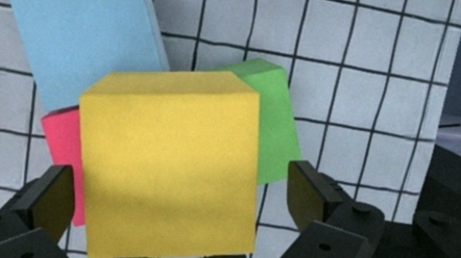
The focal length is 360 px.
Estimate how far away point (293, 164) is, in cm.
13.7
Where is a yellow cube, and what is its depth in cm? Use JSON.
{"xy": [146, 185], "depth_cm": 14.4}
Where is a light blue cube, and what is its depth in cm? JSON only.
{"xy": [64, 13], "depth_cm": 19.7}
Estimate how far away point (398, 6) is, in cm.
27.6
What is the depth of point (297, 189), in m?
0.132
